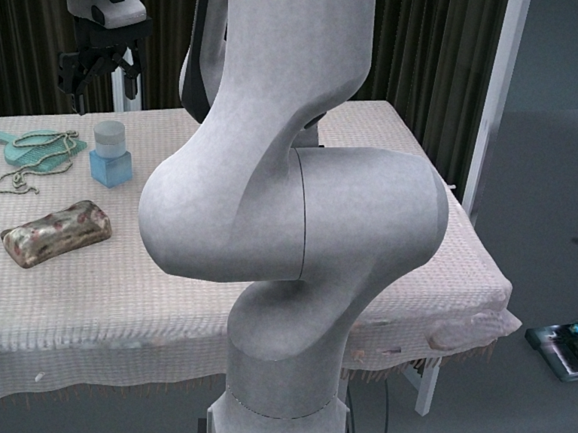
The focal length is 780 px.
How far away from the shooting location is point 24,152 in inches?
52.78

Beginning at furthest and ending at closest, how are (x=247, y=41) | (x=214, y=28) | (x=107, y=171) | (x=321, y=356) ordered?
(x=107, y=171) → (x=214, y=28) → (x=321, y=356) → (x=247, y=41)

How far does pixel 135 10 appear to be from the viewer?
1100mm

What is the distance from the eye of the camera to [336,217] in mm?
605

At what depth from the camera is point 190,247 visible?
600mm

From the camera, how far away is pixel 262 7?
0.546 m

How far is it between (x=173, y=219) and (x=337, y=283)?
0.475 ft

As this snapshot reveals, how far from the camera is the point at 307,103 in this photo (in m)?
0.565

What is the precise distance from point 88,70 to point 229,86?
65.9 cm

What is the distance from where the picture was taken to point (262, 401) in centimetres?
71.4

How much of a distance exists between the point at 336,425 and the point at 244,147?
0.331 metres

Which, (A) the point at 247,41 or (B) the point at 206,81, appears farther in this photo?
(B) the point at 206,81

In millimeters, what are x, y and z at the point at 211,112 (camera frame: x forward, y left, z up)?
(610, 61, 81)

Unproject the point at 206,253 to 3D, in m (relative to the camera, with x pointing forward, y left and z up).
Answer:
(0.602, 0.063, -0.029)

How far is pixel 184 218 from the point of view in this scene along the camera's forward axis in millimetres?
594

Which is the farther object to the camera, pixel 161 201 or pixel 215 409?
pixel 215 409

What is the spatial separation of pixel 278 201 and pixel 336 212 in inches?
1.82

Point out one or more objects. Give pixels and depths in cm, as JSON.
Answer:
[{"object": "shiny spotted packet", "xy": [82, 225], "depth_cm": 115.9}, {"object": "beige twisted cord", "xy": [65, 134], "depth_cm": 138.0}, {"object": "pale round jar", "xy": [119, 149], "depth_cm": 127.4}, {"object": "blue block", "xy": [101, 166], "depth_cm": 127.8}]
